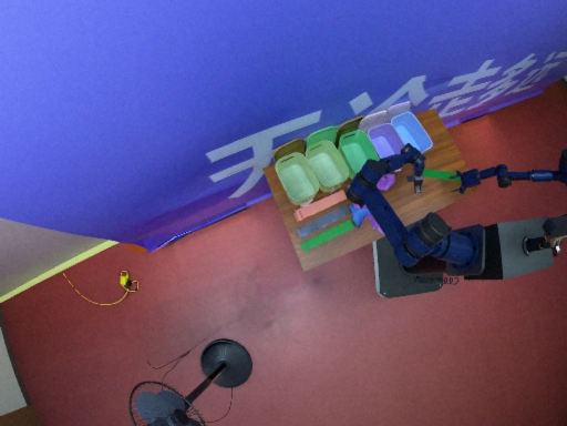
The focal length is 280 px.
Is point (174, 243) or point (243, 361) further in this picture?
point (174, 243)

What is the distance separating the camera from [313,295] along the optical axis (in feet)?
6.85

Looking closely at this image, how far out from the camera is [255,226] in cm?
221.5

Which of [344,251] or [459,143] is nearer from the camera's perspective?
[344,251]

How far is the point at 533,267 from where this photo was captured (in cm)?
67.8

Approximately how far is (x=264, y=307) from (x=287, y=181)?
3.522 feet

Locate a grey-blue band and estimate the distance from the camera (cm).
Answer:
[330,219], 146.4 cm

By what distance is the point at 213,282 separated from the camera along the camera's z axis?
2135mm

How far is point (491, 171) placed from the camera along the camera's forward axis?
3.747 feet

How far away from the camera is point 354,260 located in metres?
2.13

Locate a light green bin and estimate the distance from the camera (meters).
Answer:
(329, 169), 1.527 meters

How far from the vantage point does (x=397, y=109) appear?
138.5 centimetres

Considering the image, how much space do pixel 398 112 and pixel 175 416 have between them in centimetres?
183.5

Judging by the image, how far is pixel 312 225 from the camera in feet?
4.79

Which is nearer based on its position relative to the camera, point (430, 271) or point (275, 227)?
point (430, 271)

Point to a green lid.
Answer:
(312, 138)

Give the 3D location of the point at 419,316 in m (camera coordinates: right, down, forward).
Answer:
(1.107, 0.845, 2.013)

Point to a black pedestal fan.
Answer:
(228, 373)

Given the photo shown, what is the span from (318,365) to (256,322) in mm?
600

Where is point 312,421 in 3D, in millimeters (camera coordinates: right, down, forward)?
(240, 1698, 1866)

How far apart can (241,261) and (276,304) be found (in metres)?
0.43
